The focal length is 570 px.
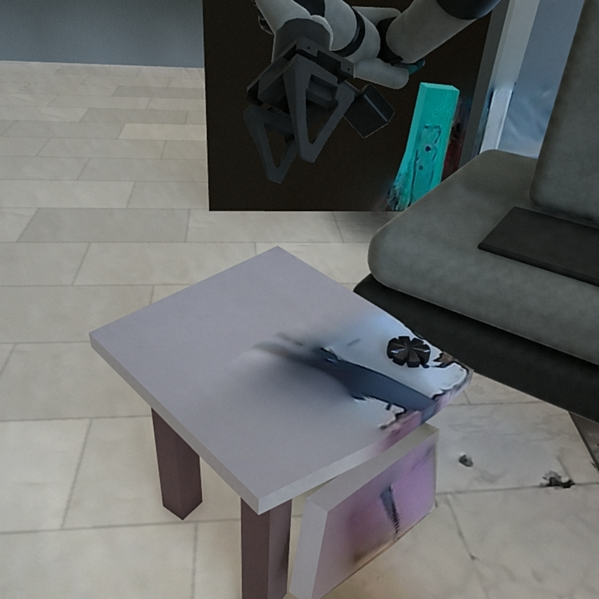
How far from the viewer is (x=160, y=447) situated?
0.527 metres

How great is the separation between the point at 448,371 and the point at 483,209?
0.419 metres

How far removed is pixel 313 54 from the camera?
0.505m

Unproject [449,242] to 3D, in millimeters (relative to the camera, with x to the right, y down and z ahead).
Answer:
(185, -71, 700)

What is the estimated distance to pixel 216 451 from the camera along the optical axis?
356 millimetres

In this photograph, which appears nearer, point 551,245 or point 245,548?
point 245,548

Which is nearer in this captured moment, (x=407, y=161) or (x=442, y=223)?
(x=442, y=223)

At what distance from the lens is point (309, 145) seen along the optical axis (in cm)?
50.9

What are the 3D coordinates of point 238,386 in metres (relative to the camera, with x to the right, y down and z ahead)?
(-0.044, 0.063, 0.411)

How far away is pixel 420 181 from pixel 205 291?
748mm

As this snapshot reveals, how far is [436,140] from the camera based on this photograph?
1.108 meters

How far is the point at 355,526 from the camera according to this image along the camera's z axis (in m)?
0.450

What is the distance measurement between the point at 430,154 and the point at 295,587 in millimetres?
889

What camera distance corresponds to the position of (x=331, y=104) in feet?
1.722

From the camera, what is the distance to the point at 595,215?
2.346 ft

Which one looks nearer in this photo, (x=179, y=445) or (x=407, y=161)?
(x=179, y=445)

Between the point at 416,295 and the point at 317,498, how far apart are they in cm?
36.3
